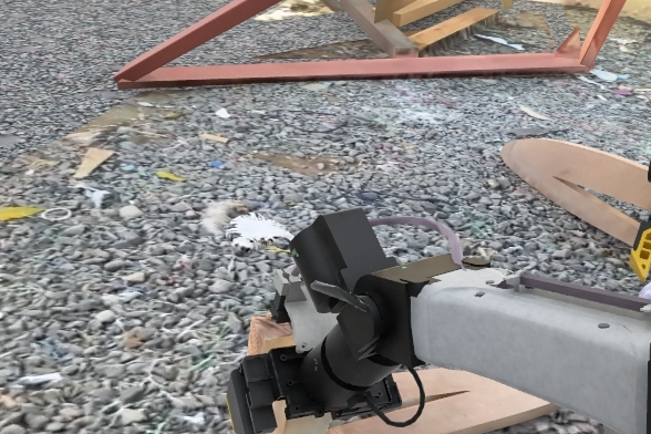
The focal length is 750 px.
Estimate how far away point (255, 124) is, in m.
1.609
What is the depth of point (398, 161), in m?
1.475
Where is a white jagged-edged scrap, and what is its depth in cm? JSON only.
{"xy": [245, 240], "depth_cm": 112.8}
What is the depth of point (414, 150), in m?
1.530
